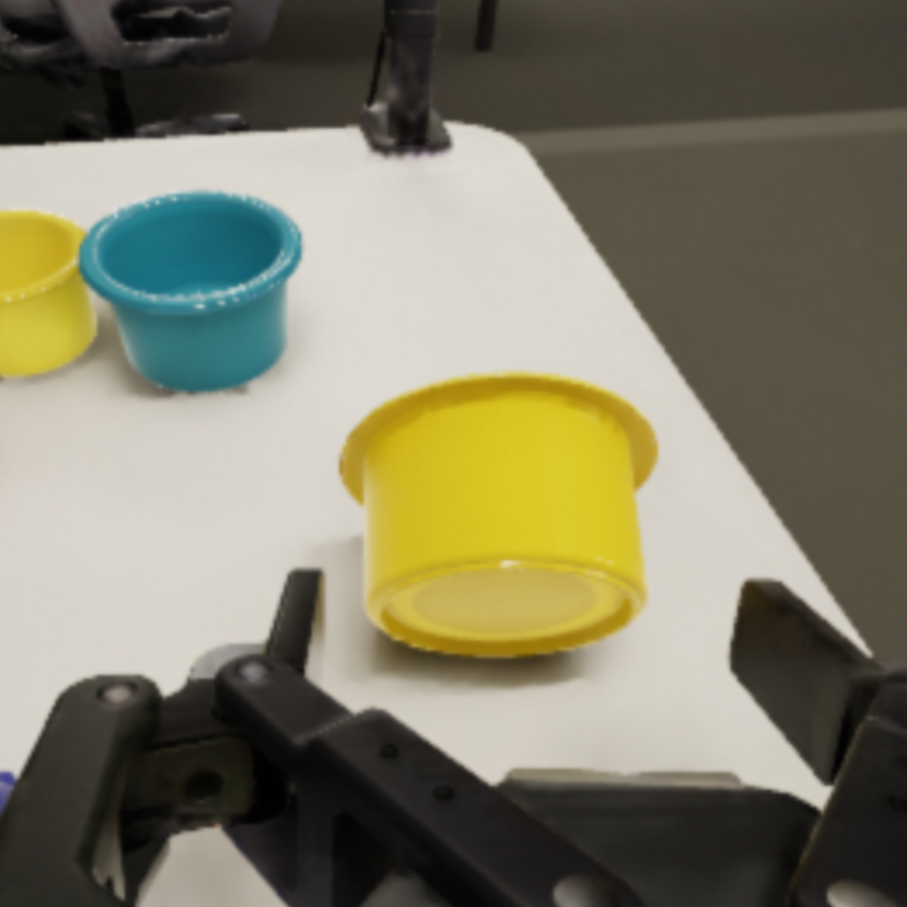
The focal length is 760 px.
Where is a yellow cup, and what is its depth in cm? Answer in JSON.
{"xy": [527, 472], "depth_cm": 17.1}
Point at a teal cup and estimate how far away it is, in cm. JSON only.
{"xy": [216, 330], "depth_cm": 27.0}
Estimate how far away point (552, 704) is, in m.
0.213
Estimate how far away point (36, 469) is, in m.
0.266
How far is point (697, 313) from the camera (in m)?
1.371
